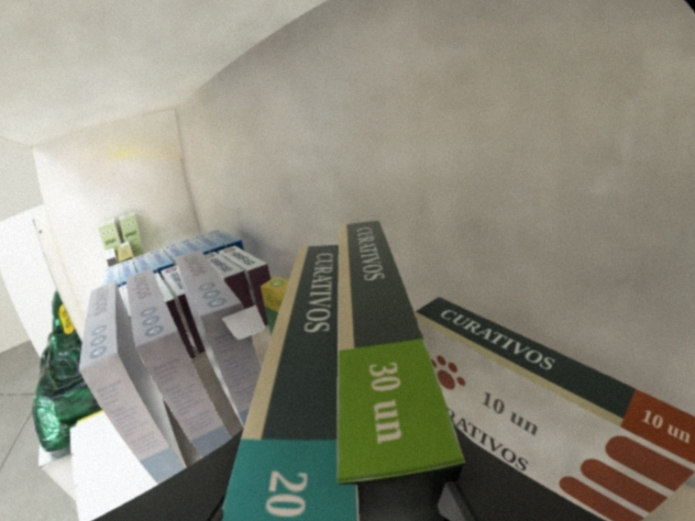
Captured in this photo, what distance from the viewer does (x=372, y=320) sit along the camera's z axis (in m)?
0.09

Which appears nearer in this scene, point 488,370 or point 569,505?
point 569,505

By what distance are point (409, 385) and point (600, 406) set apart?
0.08 meters

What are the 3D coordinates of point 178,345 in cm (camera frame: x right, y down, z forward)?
(-8.5, 4.3, 15.1)

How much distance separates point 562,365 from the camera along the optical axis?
0.360 feet

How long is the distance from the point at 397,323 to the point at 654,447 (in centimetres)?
10.0

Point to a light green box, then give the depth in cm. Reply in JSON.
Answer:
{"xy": [134, 235], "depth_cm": 54.9}

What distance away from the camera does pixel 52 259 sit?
0.50 m

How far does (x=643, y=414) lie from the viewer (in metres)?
0.08

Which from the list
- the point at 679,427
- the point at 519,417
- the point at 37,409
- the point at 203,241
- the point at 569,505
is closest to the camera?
the point at 569,505

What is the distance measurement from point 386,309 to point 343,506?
2.26 inches

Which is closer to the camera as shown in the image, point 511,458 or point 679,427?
point 679,427

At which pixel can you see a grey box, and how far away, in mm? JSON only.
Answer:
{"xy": [185, 383], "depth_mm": 157}

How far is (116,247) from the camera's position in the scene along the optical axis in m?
0.53

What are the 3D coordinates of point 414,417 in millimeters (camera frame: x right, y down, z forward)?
(12, 28, 55)

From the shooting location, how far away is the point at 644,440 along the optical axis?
0.07 meters

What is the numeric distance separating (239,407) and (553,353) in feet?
0.57

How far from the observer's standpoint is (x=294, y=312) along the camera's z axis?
0.316ft

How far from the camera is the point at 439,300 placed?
0.553 ft
